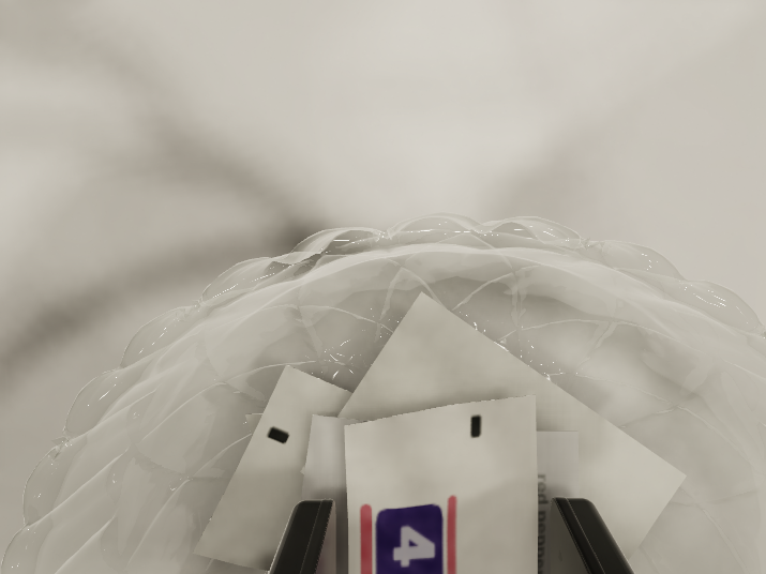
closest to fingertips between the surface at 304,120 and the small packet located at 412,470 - The small packet located at 412,470.
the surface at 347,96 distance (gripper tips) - 9.1 cm.
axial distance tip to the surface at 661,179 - 3.7 cm.
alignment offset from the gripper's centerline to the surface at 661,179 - Right by 5.0 cm, up by 6.3 cm.
